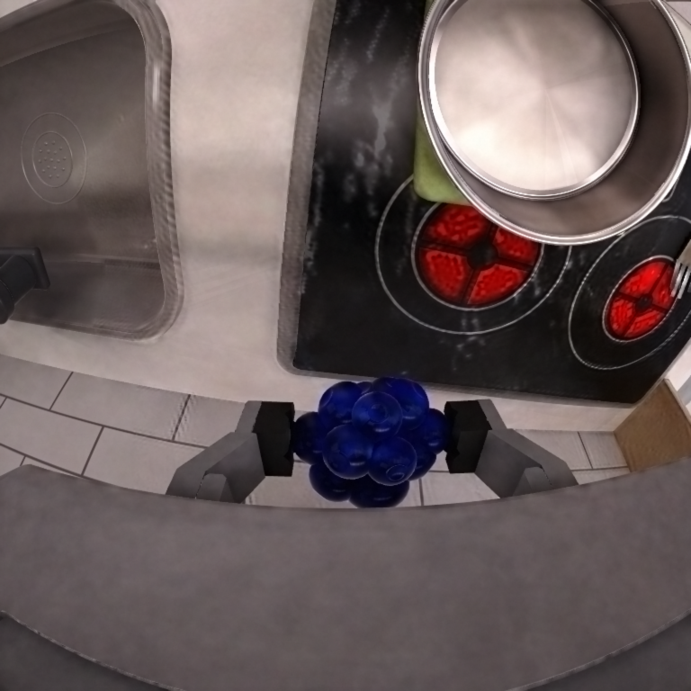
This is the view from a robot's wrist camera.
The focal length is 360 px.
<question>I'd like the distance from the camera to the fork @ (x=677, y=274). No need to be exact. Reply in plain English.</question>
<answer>About 13 cm from the camera.</answer>
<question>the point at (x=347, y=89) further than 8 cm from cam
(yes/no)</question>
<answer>Yes.</answer>
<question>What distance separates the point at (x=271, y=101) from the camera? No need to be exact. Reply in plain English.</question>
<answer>Somewhere near 11 cm.</answer>
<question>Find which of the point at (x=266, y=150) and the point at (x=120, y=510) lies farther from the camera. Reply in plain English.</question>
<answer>The point at (x=266, y=150) is more distant.</answer>
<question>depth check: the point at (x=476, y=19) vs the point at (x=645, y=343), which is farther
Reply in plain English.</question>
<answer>The more distant is the point at (x=645, y=343).</answer>
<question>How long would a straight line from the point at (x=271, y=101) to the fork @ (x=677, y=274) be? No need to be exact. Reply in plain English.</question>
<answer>Roughly 22 cm.</answer>
